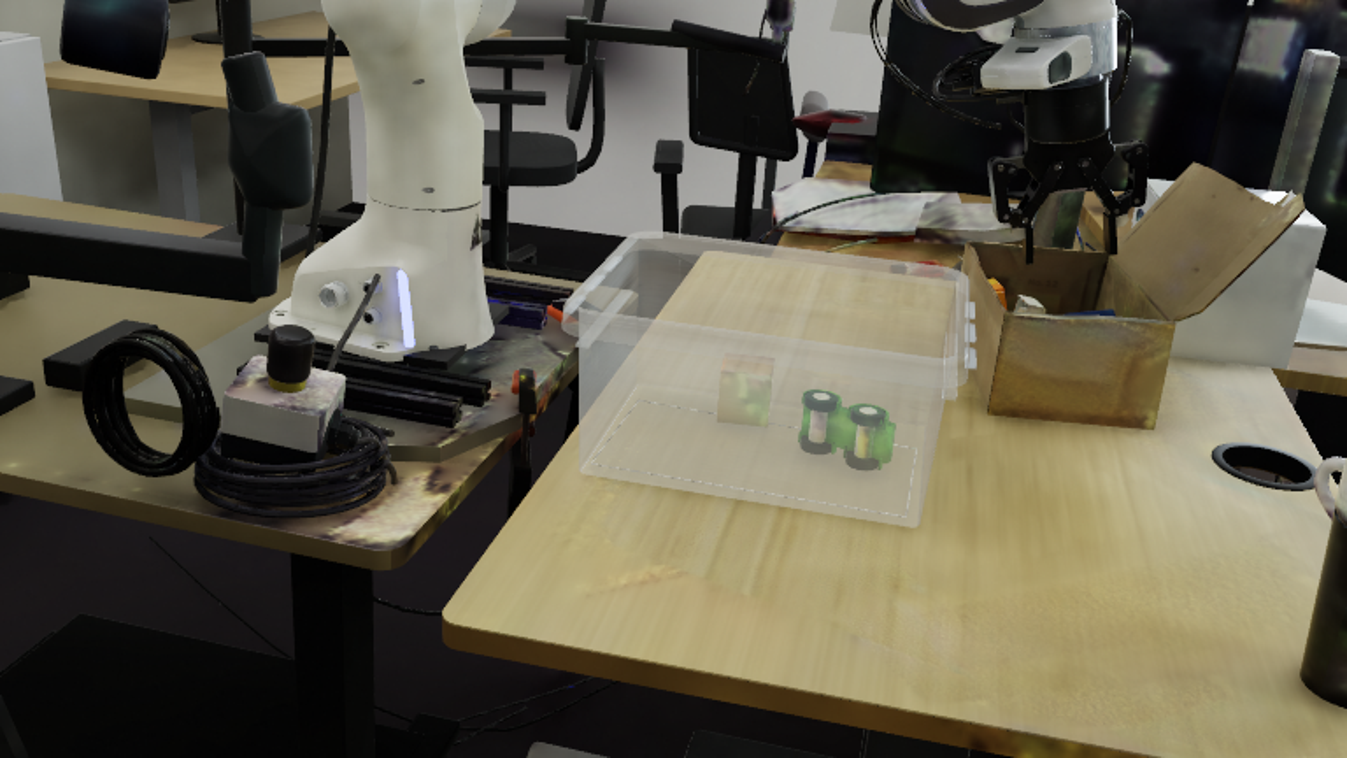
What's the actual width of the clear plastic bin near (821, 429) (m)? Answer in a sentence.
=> The breadth of the clear plastic bin near (821, 429) is about 0.296 meters.
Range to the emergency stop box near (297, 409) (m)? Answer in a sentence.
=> The camera sees the emergency stop box near (297, 409) at a depth of 0.922 meters.
